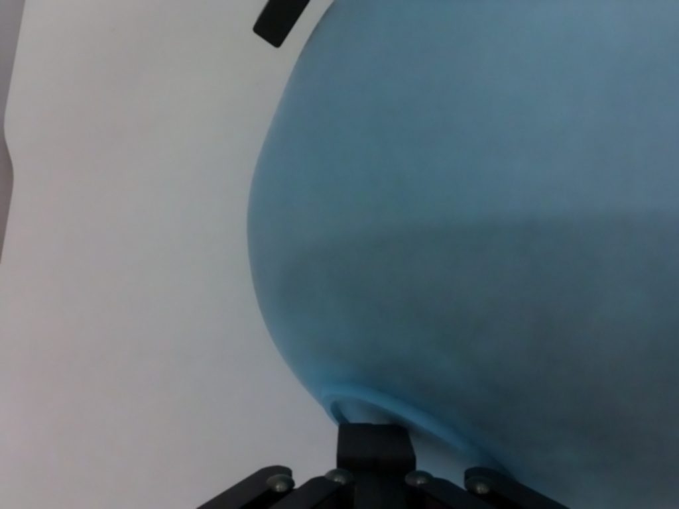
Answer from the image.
the spot at (617, 394) depth: 11.4 cm.
depth of the spot at (154, 97): 39.8 cm.
the spot at (581, 195) depth value: 10.9 cm.
point-to-point distance the spot at (617, 394)–the spot at (659, 455): 1.7 cm.
true distance the spot at (581, 195) to the spot at (635, 377): 3.1 cm.
the spot at (659, 455) z distance from camera: 12.0 cm.
